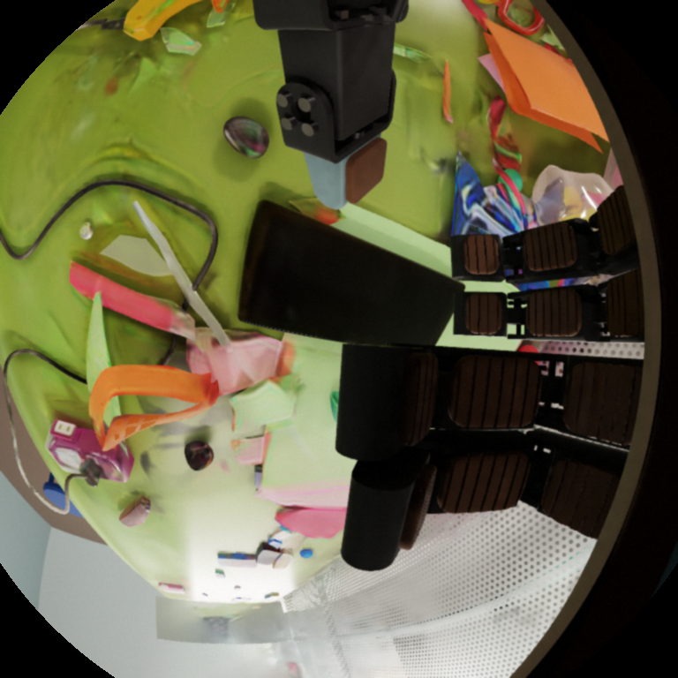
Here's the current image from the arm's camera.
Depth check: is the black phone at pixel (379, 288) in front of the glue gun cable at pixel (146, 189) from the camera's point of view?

no

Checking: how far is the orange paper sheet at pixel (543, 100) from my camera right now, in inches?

4.4 in

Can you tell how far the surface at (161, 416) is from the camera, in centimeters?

17.9 cm

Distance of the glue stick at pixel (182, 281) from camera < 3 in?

no

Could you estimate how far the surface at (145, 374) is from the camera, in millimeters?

154 mm

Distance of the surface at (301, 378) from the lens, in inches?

9.1 in

